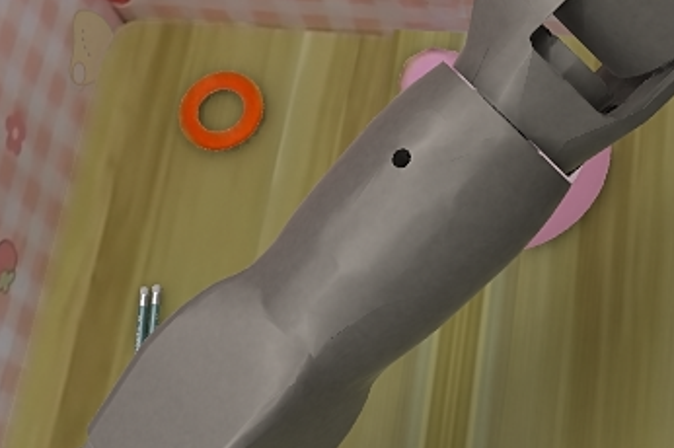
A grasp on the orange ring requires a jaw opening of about 0.075 metres.
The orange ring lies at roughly 1.129 metres from the camera.
